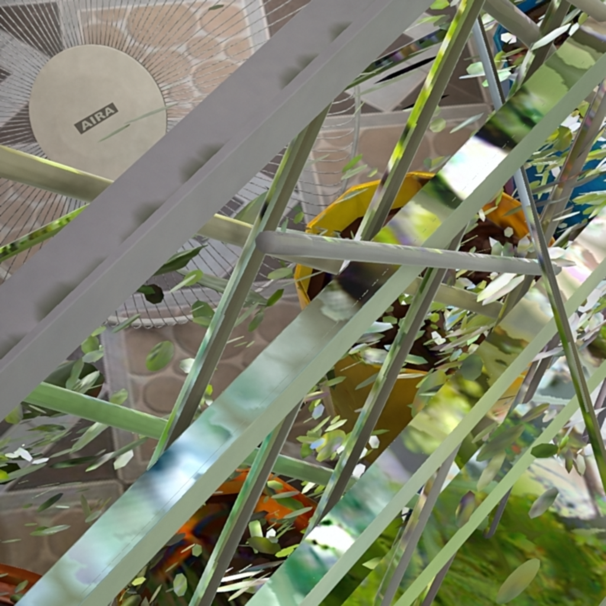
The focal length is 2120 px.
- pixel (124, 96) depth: 1.82 meters
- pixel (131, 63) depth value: 1.81 meters
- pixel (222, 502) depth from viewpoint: 1.64 meters
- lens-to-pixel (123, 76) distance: 1.82 meters
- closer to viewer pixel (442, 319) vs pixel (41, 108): pixel (442, 319)
